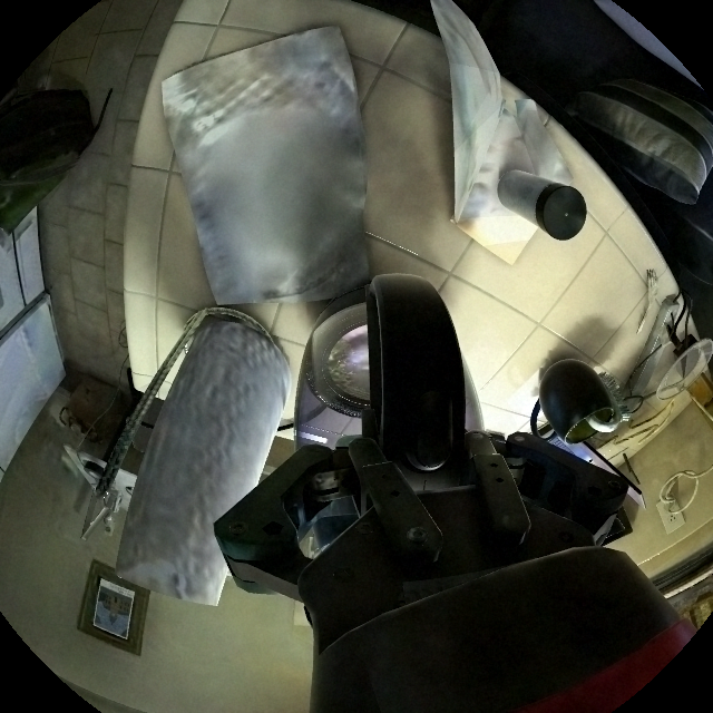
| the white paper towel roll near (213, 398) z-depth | 9.8 in |
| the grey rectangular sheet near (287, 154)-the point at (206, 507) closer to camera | the point at (206, 507) |
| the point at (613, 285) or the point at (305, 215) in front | the point at (305, 215) |
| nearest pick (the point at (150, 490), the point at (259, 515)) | the point at (259, 515) |
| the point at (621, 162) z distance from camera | 15.7 in |
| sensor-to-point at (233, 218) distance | 10.1 in |
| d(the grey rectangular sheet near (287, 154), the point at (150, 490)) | 11.7 in |
